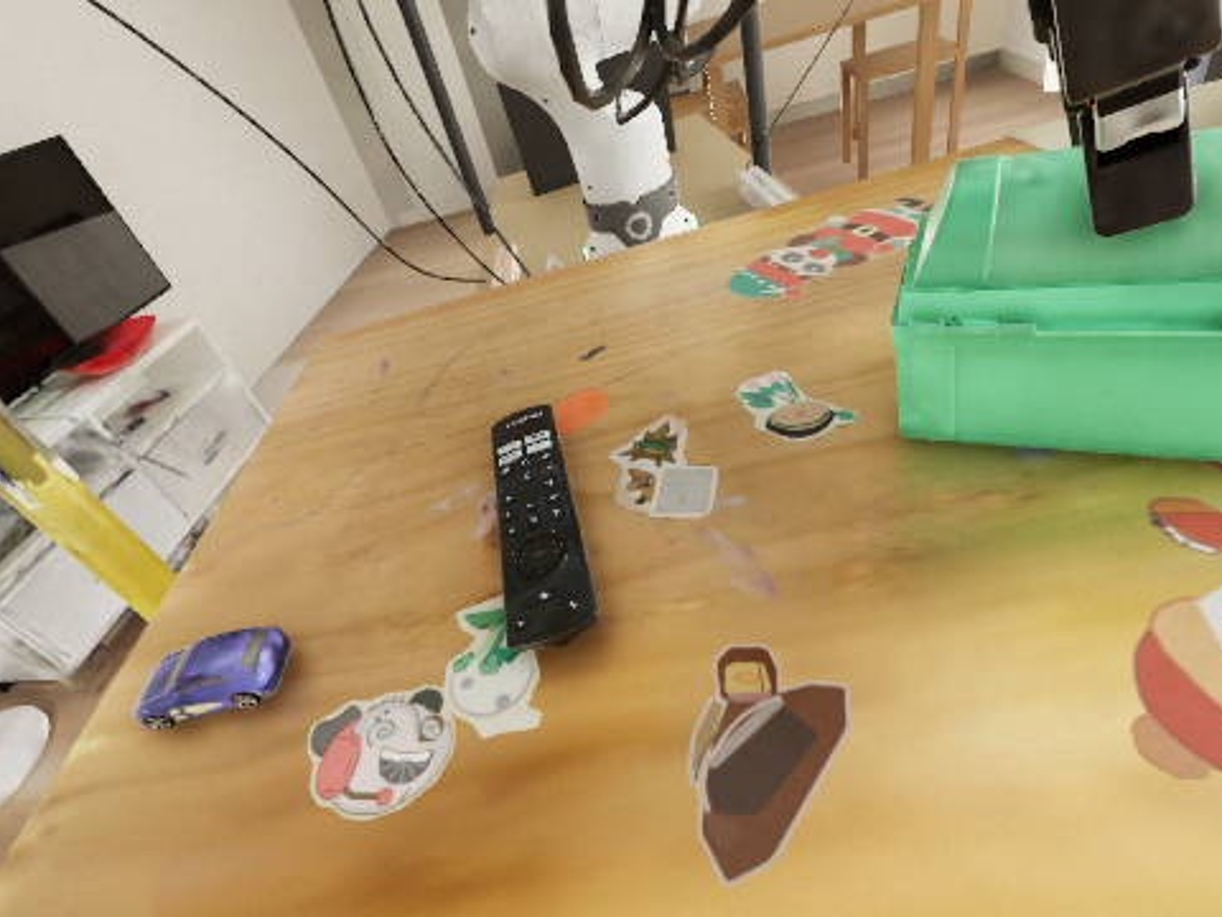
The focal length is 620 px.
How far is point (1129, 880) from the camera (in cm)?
14.7
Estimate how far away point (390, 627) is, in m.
0.277
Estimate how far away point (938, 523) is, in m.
0.237
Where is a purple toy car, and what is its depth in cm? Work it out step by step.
Pixel: (222, 666)
Edges: (140, 694), (289, 656)
Apparent size = sqrt((289 - 140)^2 + (694 - 656)^2) = 154 px
True size ≈ 6.4 cm
Distance = focal length * true size / apparent size = 620 * 6.4 / 154 = 25.8 cm
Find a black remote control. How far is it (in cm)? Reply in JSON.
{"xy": [551, 526], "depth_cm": 27.4}
